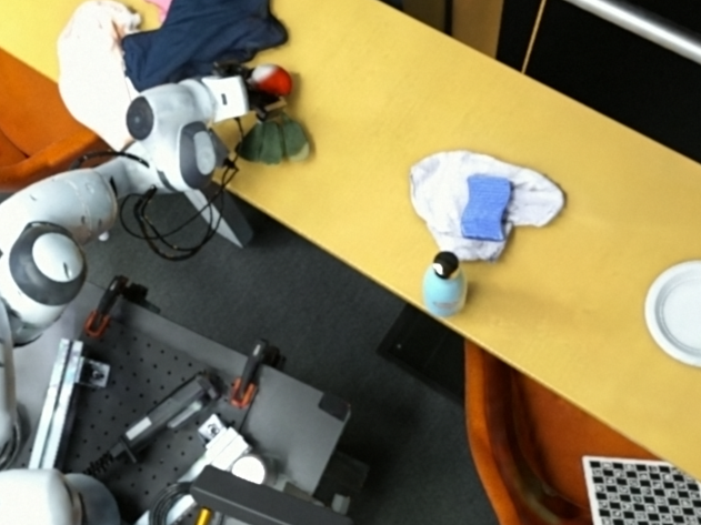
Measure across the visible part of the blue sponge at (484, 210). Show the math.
Physical size ≈ 11.2 cm
Edges: (480, 240), (489, 176)
Apparent size = √((489 − 480)² + (240 − 176)²) = 65 px
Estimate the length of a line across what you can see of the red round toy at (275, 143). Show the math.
Physical size ≈ 12.3 cm
Edges: (241, 158), (303, 131)
Apparent size = √((303 − 241)² + (158 − 131)²) = 68 px
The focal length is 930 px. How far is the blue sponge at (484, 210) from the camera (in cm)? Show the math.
Depth = focal length × physical size ÷ apparent size = 930 × 11.2 ÷ 65 = 160.2 cm
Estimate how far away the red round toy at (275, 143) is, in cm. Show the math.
Depth = focal length × physical size ÷ apparent size = 930 × 12.3 ÷ 68 = 168.2 cm
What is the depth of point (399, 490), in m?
2.234
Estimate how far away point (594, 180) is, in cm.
159.9
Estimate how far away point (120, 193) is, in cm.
154.1
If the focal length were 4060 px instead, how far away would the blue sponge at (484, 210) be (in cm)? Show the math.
Depth = focal length × physical size ÷ apparent size = 4060 × 11.2 ÷ 65 = 699.6 cm
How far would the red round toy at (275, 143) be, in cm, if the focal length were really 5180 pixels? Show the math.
Depth = focal length × physical size ÷ apparent size = 5180 × 12.3 ÷ 68 = 937.0 cm
